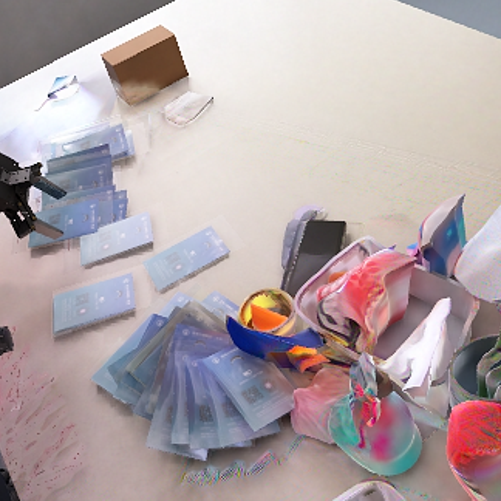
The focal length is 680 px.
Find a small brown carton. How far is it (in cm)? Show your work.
Position in the image: (133, 67)
Edges: (111, 82), (179, 48)
Span in pixels = sqrt((179 - 111)**2 + (82 - 48)**2) = 76 px
Actual span ~ 17.5 cm
Distance from the camera = focal length * actual span / span in pixels = 680 * 17.5 / 76 = 156.6 cm
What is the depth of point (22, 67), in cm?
300.8
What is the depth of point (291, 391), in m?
0.910
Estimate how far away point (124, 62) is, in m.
1.504
